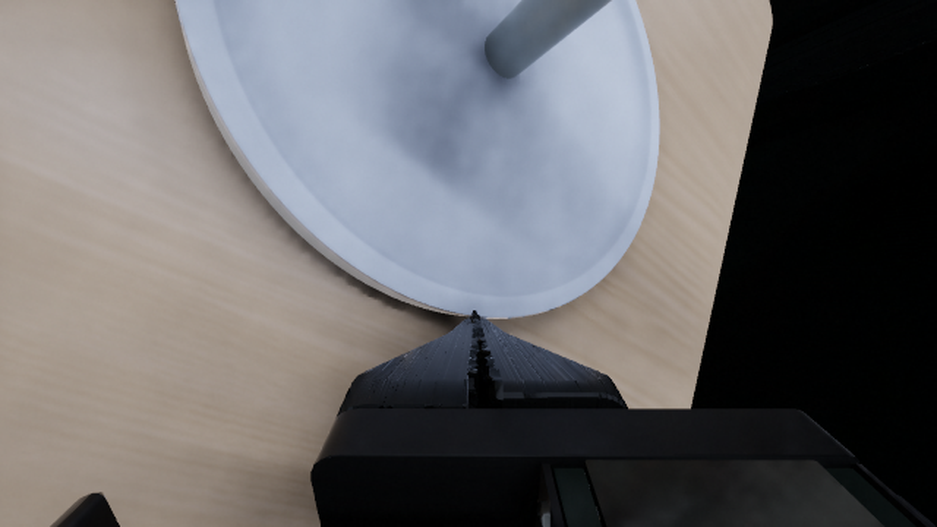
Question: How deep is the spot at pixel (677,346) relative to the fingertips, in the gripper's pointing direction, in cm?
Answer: 6.6 centimeters

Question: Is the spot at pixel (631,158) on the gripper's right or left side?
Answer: Right

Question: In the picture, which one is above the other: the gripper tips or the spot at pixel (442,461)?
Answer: The gripper tips

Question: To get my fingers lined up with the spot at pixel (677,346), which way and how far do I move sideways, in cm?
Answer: 12.2 centimeters right

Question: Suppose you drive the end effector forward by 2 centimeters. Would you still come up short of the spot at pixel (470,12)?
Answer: Yes

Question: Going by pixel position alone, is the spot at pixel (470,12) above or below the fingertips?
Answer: Above

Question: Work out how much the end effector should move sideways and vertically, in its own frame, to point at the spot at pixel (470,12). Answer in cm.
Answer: 0.2 centimeters left and 11.3 centimeters up

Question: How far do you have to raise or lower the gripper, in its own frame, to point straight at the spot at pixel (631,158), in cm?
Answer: 5.7 centimeters up

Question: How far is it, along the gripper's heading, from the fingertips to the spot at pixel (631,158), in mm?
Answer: 75 millimeters

